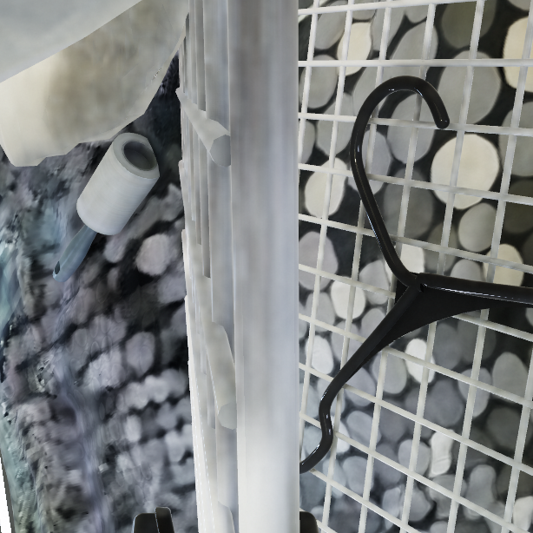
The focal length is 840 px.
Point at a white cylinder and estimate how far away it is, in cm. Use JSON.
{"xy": [97, 208], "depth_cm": 91.8}
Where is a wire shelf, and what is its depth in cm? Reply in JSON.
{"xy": [233, 446], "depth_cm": 11.8}
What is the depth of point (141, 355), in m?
0.891
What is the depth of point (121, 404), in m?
0.931
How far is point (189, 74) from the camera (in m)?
0.183
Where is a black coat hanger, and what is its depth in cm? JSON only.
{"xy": [415, 294], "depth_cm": 38.4}
